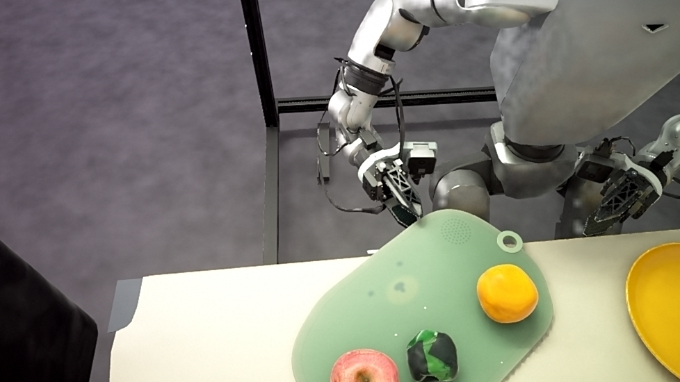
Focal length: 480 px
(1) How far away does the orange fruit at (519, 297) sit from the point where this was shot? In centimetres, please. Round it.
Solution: 53
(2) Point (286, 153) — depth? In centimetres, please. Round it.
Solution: 177
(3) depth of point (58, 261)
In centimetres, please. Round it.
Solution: 153
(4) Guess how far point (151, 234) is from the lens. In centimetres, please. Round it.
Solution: 158
